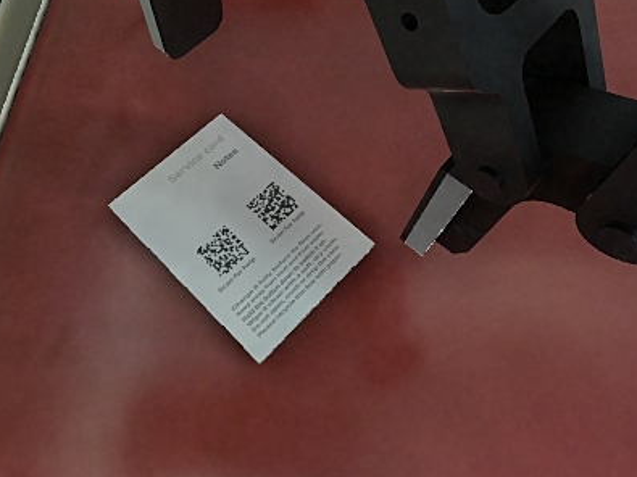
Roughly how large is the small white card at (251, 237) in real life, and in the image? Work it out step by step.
Actual size ≈ 7.0 cm
Opposite edges: (169, 155), (316, 302)
Apparent size = √((316 − 169)² + (302 − 155)²) = 208 px
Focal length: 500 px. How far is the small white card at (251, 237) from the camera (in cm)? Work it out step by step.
Distance = focal length × actual size ÷ apparent size = 500 × 7.0 ÷ 208 = 16.8 cm
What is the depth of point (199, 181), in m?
0.167
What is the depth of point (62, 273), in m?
0.160
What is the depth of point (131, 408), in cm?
14.2
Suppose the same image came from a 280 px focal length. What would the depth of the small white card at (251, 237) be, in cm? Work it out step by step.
Distance = focal length × actual size ÷ apparent size = 280 × 7.0 ÷ 208 = 9.4 cm
